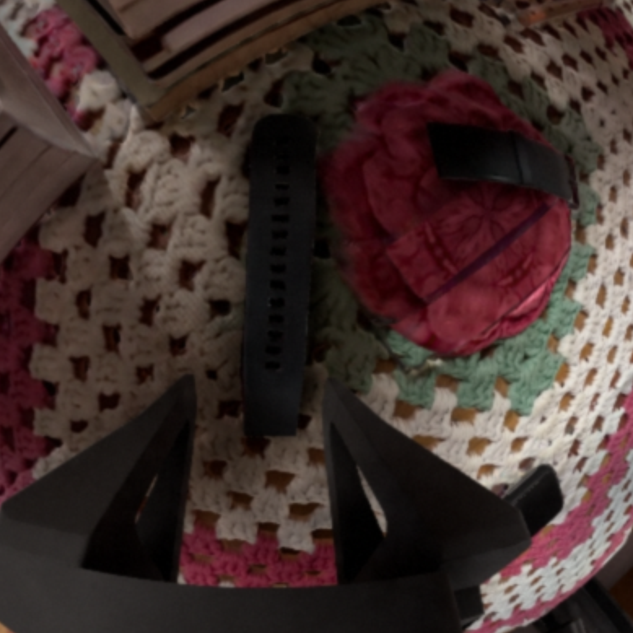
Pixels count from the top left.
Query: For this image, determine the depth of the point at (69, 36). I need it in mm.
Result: 95
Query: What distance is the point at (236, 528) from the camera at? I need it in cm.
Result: 13.8
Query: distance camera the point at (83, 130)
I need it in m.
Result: 0.106
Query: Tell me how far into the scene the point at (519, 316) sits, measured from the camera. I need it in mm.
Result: 130
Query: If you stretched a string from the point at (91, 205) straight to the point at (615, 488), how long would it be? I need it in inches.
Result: 13.7
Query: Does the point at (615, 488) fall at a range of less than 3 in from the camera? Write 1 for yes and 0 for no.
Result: 0
